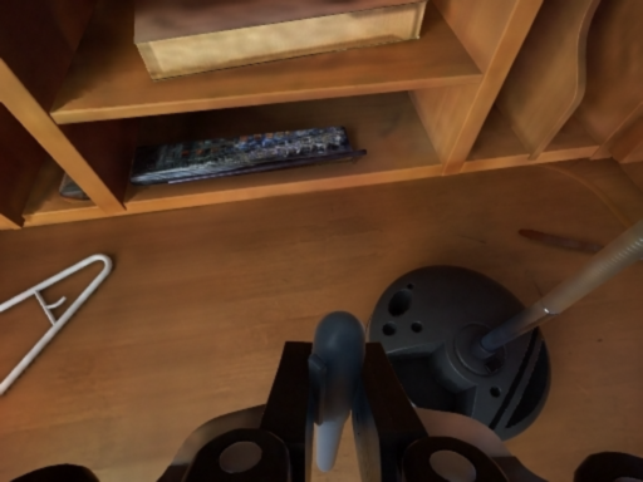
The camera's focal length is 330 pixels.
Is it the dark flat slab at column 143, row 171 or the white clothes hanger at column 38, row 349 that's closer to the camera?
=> the dark flat slab
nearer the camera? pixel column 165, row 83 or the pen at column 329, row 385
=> the pen at column 329, row 385
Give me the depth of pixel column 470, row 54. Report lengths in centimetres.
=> 22.1 cm
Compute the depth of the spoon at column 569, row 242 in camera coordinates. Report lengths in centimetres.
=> 42.0 cm
